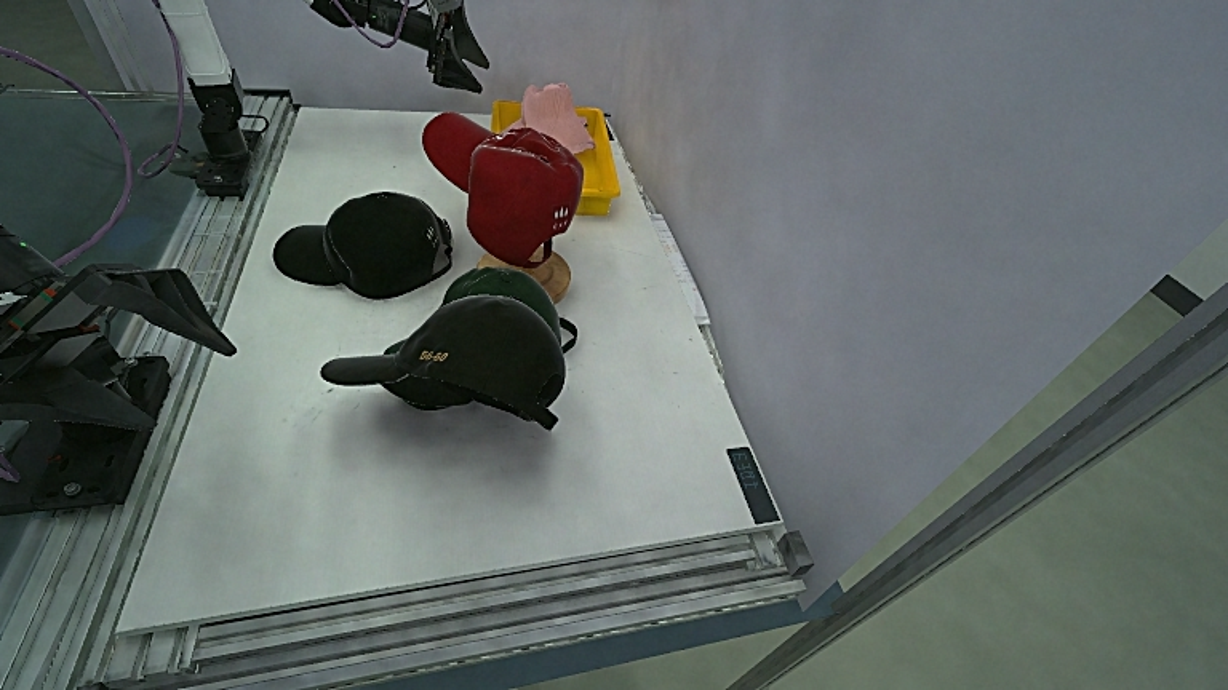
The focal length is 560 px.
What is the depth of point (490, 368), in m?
0.542
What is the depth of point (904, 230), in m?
0.487
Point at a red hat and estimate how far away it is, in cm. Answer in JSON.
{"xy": [486, 165], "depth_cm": 71.9}
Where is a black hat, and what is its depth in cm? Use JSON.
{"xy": [462, 339], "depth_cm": 55.5}
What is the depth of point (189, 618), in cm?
53.3
